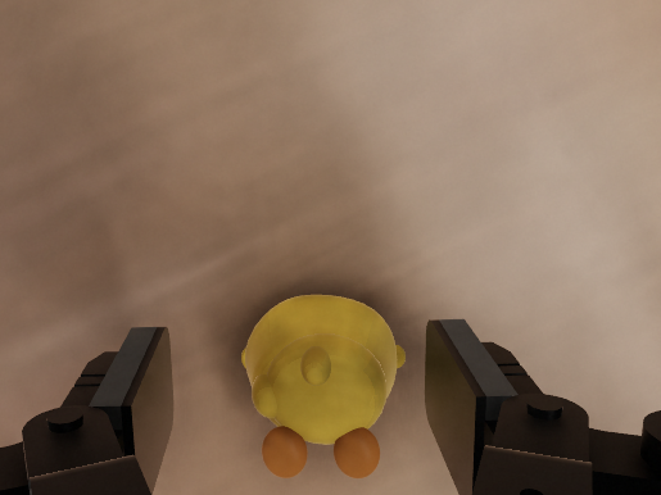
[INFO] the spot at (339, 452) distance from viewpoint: 15.6 centimeters.
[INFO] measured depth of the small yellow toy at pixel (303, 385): 15.2 centimeters.
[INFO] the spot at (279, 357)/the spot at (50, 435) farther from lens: The spot at (279, 357).
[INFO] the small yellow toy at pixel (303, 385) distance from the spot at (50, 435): 5.8 centimeters.
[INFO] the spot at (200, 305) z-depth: 18.0 centimeters.
